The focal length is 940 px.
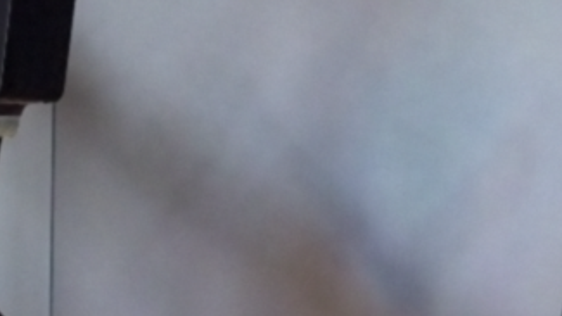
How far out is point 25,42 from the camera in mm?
320

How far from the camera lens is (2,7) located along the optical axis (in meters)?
0.316

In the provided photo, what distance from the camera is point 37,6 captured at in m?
0.321

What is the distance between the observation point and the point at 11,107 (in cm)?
33.8

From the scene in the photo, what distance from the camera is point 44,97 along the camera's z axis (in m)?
0.332

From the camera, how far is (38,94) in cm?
33.0

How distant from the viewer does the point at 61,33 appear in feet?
1.087
